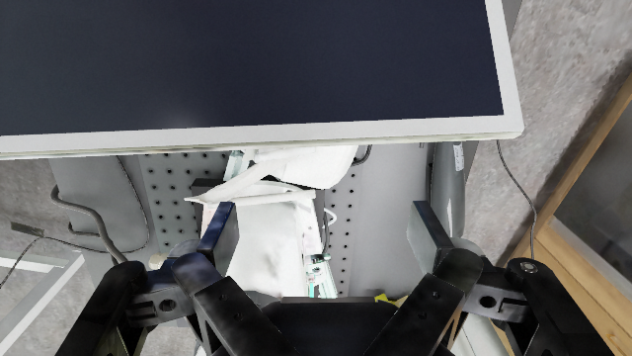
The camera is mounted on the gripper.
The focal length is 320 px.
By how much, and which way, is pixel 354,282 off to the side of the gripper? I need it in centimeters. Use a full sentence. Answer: The off-center distance of pixel 354,282 from the gripper centerline is 6.3 cm to the right.
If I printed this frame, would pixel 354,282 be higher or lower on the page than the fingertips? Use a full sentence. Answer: Pixel 354,282 is lower in the frame.
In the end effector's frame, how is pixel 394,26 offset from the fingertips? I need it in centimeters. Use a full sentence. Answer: Using the gripper's own axes, the move from the fingertips to pixel 394,26 is 3.0 cm to the right, 8.6 cm up and 0.6 cm forward.
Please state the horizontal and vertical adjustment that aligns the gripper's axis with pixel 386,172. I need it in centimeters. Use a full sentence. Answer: The sideways and vertical offset from the gripper's axis to pixel 386,172 is 9.8 cm to the right and 11.0 cm down.
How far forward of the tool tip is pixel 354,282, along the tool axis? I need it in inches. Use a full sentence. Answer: Projected onto the approach axis, the distance from the fingertips to pixel 354,282 comes to 11.1 in.
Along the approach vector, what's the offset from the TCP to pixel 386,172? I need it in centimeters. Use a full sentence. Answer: The remaining forward travel before the fingers are even with pixel 386,172 is 27.6 cm.
